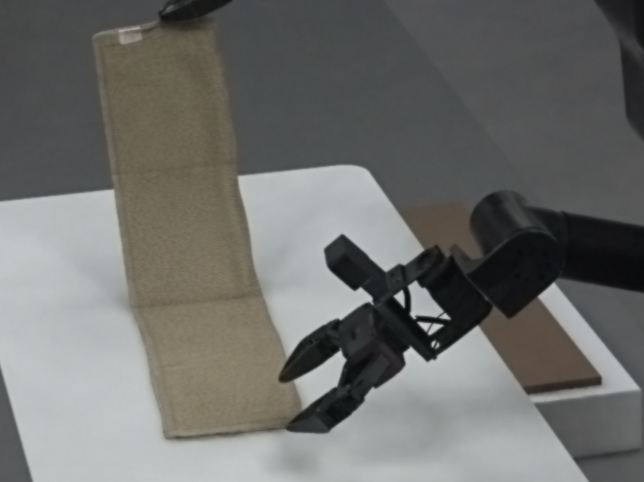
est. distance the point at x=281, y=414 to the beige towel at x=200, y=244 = 0.43 m
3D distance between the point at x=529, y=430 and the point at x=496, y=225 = 0.29 m
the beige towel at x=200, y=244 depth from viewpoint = 3.60 m
